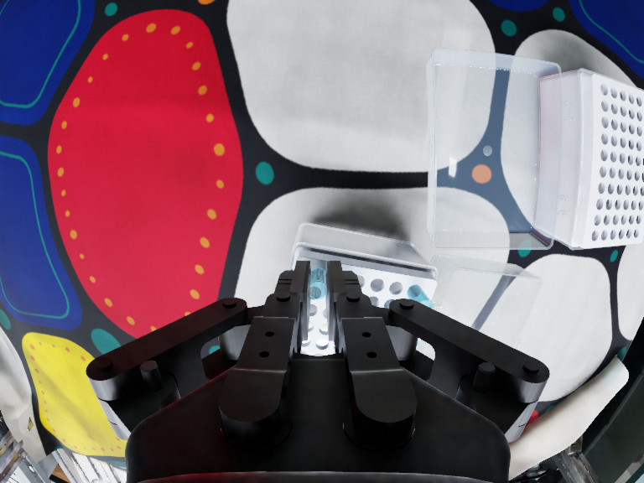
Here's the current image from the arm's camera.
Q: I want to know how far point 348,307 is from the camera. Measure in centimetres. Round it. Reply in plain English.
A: Roughly 11 cm from the viewpoint.
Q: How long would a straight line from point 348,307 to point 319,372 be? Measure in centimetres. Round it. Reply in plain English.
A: About 3 cm apart.
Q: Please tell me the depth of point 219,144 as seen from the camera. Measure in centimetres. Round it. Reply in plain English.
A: Looks like 20 cm.
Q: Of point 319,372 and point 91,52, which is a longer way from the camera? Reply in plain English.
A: I'd go with point 91,52.
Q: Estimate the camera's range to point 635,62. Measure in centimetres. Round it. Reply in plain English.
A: It's roughly 17 cm from the lens.
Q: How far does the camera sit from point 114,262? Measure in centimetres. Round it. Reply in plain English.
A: The depth is 23 cm.
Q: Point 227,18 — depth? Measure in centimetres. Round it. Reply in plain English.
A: Maybe 18 cm.
